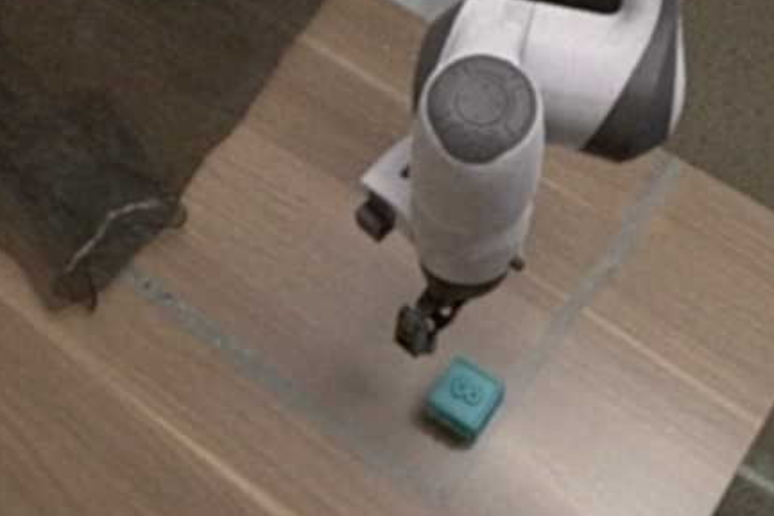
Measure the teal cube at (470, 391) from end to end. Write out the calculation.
True size: about 6.8 cm
Opposite edges: (447, 427), (484, 371)
Size in the image = sqrt((484 - 447)^2 + (427 - 371)^2) = 67 px
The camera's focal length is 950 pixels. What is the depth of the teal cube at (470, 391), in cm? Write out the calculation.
Distance from the camera = focal length * true size / size in the image = 950 * 6.8 / 67 = 96.4 cm
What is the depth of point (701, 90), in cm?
214.6
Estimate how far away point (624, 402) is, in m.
0.945
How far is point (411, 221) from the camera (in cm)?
69.3
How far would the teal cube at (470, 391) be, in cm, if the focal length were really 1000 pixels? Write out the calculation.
Distance from the camera = focal length * true size / size in the image = 1000 * 6.8 / 67 = 101.5 cm
